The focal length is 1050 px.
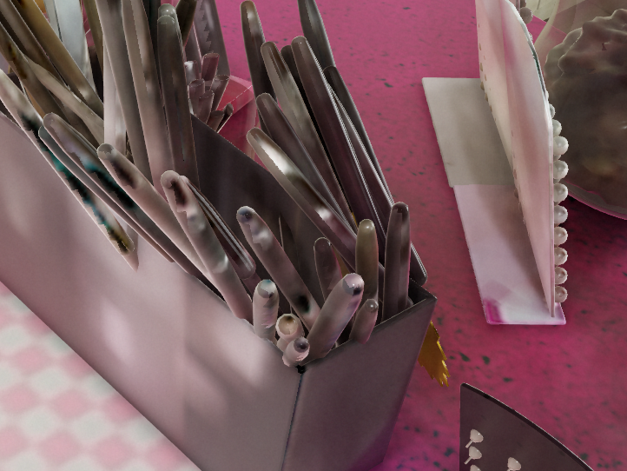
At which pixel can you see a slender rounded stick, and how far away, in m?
(264, 314), 0.279 m

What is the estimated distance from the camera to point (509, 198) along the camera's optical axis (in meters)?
0.533

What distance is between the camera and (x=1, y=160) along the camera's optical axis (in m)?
0.408

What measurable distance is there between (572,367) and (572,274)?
0.059m

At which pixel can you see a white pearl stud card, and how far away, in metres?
(519, 245), 0.508 metres

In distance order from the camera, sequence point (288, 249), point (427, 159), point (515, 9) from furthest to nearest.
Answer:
point (427, 159) → point (515, 9) → point (288, 249)

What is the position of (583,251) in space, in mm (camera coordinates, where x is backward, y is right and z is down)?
(-513, 131, 8)

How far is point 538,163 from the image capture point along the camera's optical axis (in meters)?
0.435

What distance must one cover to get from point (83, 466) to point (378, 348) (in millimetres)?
136

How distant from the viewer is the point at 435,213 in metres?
0.524

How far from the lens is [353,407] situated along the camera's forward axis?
1.174 ft

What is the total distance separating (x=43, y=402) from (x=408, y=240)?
0.589 feet

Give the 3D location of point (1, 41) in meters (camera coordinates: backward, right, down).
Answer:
(-0.362, -0.107, -0.066)

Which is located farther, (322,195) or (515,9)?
(515,9)

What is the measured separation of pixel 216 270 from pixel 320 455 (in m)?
0.103

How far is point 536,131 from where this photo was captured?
428 millimetres

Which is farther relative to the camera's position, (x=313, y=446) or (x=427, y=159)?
(x=427, y=159)

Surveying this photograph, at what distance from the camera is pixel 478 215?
20.53 inches

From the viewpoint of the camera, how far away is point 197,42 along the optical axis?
22.05 inches
